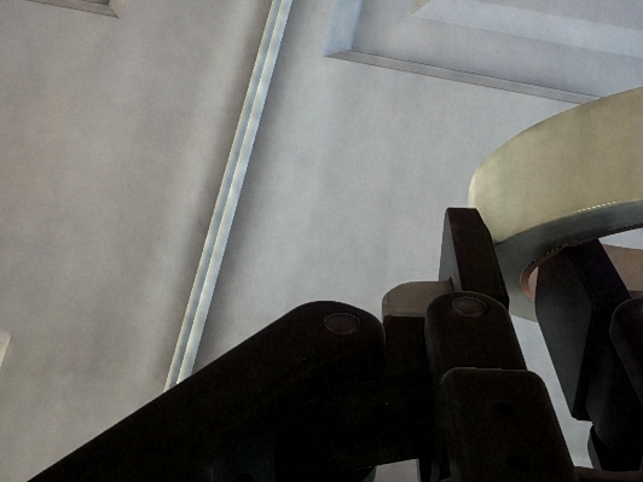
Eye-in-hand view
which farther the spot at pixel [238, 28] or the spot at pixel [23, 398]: The spot at pixel [238, 28].
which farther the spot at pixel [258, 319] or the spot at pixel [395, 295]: The spot at pixel [258, 319].
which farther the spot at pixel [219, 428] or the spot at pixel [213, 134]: The spot at pixel [213, 134].
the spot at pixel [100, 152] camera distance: 41.0 centimetres.
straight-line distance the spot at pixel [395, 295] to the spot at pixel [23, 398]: 27.5 centimetres.
